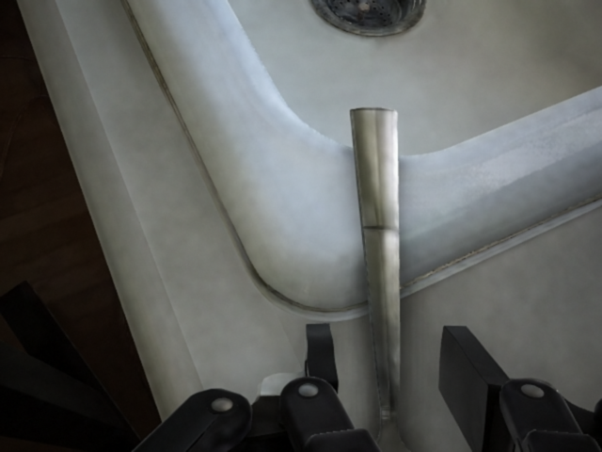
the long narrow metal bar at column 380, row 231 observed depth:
21.1 cm
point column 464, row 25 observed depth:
52.9 cm
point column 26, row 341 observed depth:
102.8 cm
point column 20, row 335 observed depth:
103.2 cm
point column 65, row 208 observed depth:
123.1 cm
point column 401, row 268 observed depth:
21.6 cm
